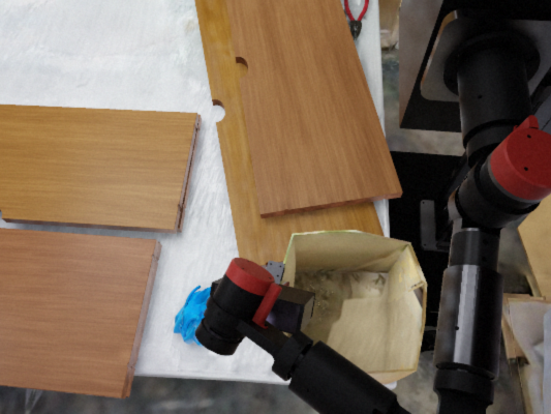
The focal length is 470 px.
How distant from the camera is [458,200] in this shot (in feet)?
1.951

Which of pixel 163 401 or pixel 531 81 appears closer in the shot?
pixel 531 81

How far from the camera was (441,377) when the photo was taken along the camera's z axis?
49.6 centimetres

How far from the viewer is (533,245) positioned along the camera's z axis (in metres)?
1.772

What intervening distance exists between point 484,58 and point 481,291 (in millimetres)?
294

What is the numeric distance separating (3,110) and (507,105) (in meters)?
1.151

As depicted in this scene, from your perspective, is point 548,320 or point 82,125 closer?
point 82,125

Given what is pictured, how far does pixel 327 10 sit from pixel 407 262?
2.590ft

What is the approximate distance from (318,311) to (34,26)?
1.182 meters

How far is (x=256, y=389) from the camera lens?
1583 millimetres

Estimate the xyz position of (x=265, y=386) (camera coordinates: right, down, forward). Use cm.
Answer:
(-3.5, 60.9, 158.6)

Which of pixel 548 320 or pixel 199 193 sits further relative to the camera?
pixel 548 320

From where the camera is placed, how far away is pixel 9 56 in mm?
1328

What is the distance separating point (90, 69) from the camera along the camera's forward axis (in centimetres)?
129.4

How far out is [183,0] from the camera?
1.409m

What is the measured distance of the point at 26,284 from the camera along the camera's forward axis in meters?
0.961

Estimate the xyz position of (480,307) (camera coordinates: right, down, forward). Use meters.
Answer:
(0.222, 0.109, 0.510)
